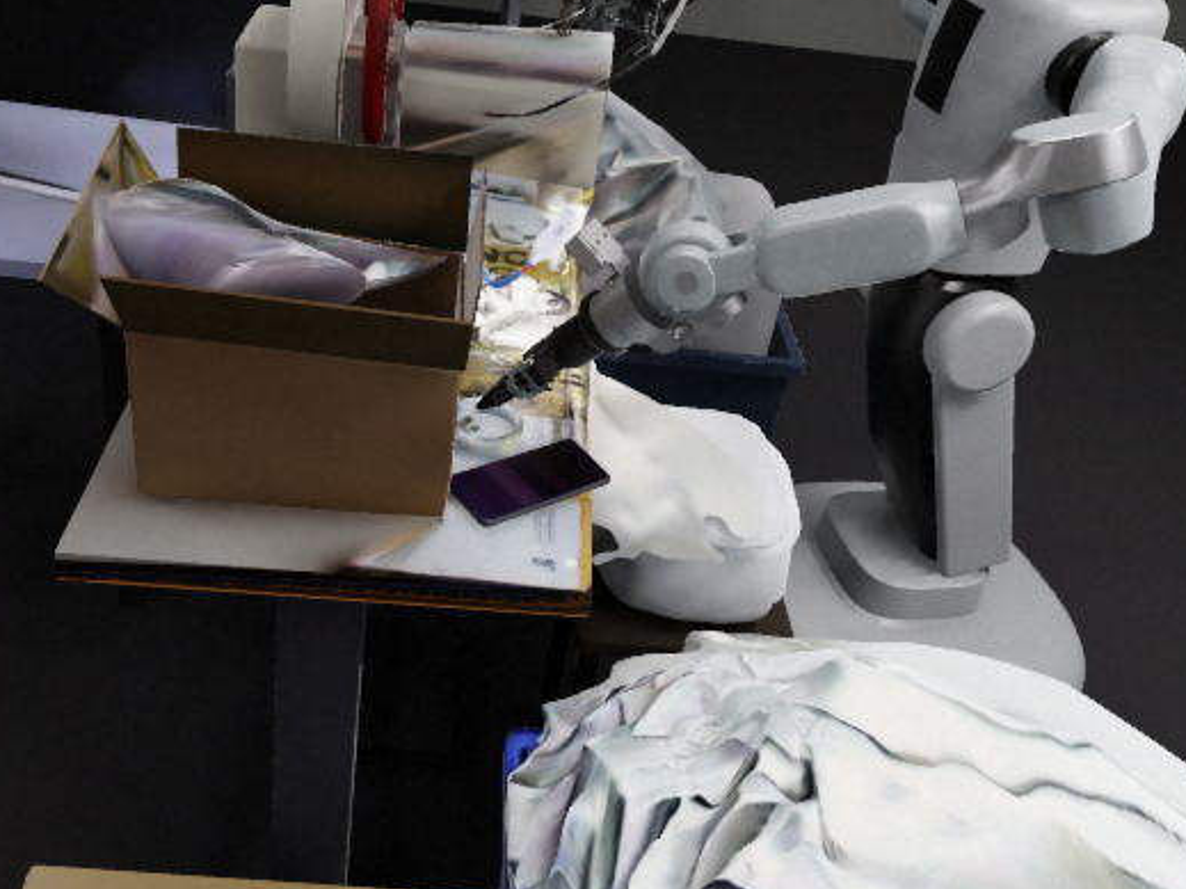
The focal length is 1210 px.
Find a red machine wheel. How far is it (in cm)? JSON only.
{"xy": [375, 53], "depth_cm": 127.9}
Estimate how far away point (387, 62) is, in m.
1.323
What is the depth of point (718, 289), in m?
1.108
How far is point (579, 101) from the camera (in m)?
1.356
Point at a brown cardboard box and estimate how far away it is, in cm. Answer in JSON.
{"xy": [382, 430], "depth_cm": 114.4}
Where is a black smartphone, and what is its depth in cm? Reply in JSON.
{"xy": [494, 490], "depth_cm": 124.8}
